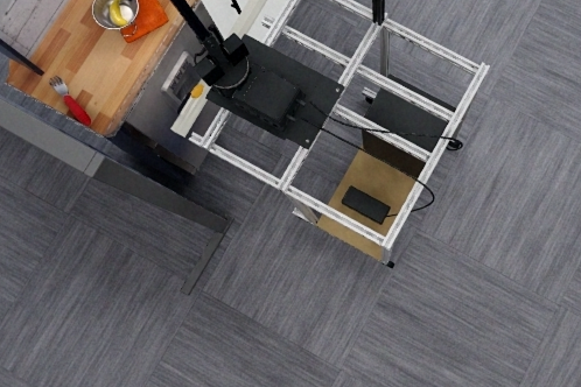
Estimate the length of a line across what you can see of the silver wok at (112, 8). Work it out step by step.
Real size ≈ 10.3 cm
Endpoints: (94, 0), (136, 18)
Apparent size = √((136 − 94)² + (18 − 0)²) = 46 px
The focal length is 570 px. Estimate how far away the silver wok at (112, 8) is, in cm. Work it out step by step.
Depth = focal length × real size / apparent size = 570 × 10.3 / 46 = 127.6 cm
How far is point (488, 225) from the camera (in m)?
1.80
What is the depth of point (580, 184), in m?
1.81
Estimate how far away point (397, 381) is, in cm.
173.3
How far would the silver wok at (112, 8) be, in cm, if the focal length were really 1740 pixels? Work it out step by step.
Depth = focal length × real size / apparent size = 1740 × 10.3 / 46 = 389.6 cm
